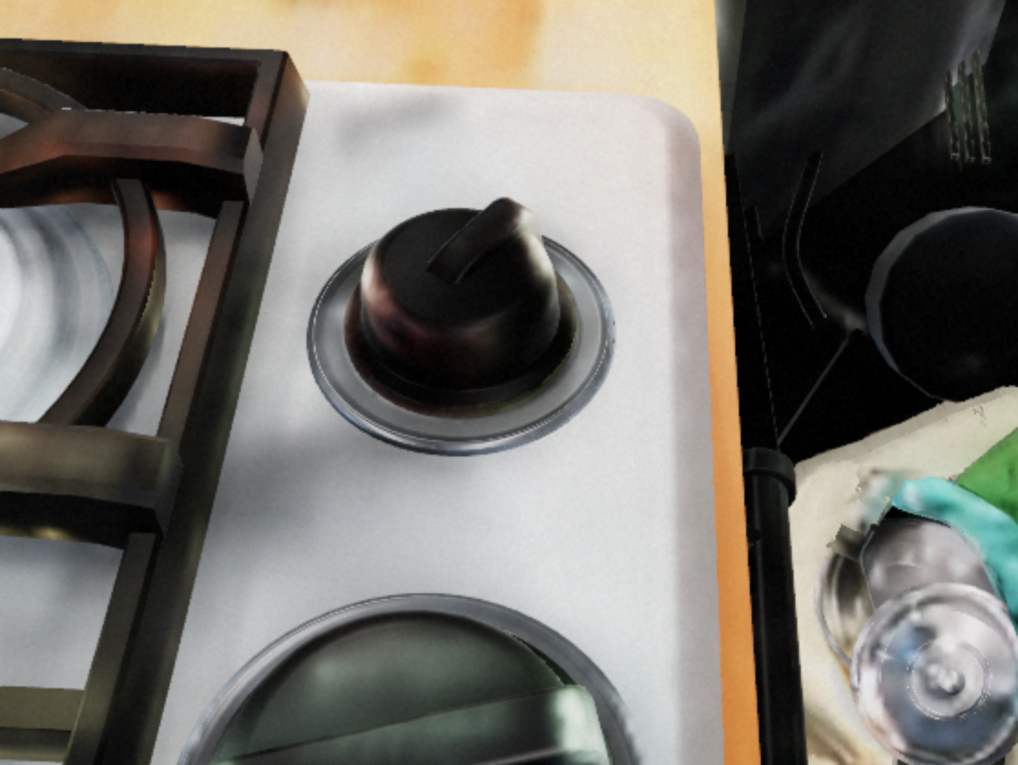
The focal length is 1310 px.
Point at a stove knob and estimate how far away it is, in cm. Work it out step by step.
Position in the image: (462, 274)
Edge pixels: (346, 351), (563, 279)
Size in pixels = sqrt((563 - 346)^2 + (351 - 279)^2) = 229 px
True size: about 3.8 cm
Distance = focal length * true size / size in pixels = 1310 * 3.8 / 229 = 21.7 cm
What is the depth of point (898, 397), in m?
0.83
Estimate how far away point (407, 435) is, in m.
0.20
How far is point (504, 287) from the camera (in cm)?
20.2
